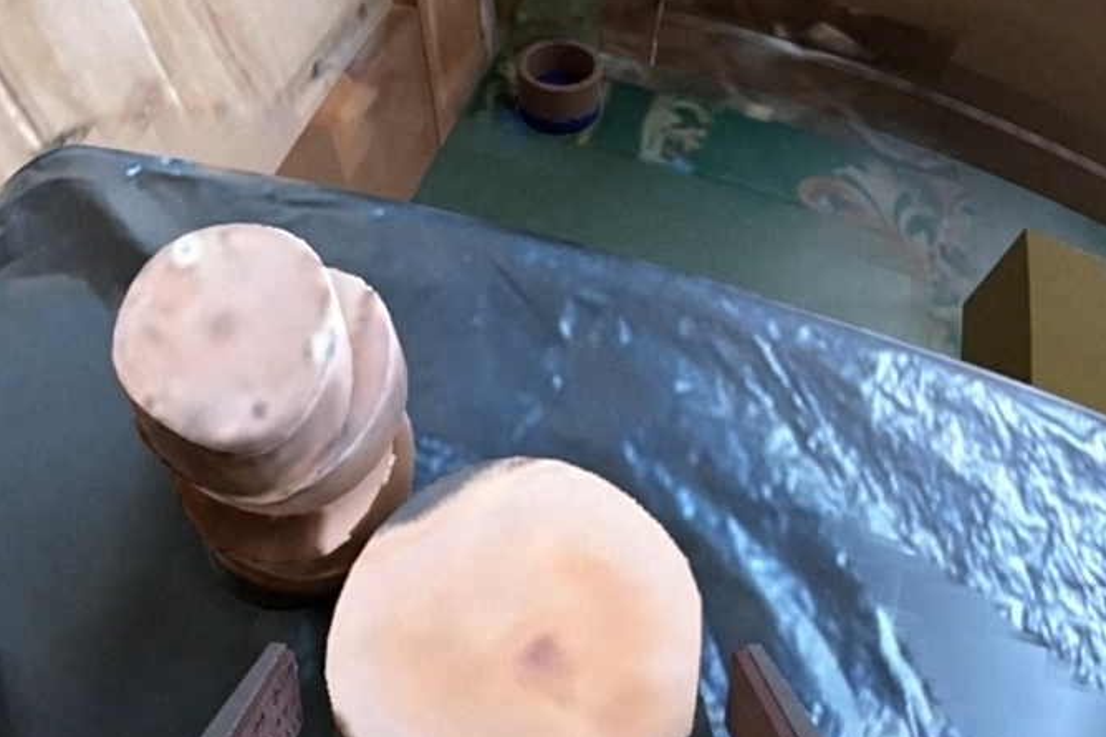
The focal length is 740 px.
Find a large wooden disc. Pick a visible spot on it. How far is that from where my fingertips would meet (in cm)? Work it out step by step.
Where the fingertips would meet: pixel (514, 694), depth ≈ 15.1 cm
Large wooden disc: pixel (482, 706), depth ≈ 14.3 cm
Forward = object depth - fingertip depth = 14.3 - 15.1 = -0.8 cm
Right of the fingertips ≈ -0.6 cm
Down from the fingertips ≈ 0.0 cm
Straight-line distance = √(forward² + right² + down²) = √((-0.8)² + (-0.6)² + 0.0²) = 1.0 cm
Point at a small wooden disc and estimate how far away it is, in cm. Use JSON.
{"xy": [244, 370], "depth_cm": 13.2}
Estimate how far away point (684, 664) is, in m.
0.146
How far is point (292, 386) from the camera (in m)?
0.130
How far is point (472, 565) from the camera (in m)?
0.156
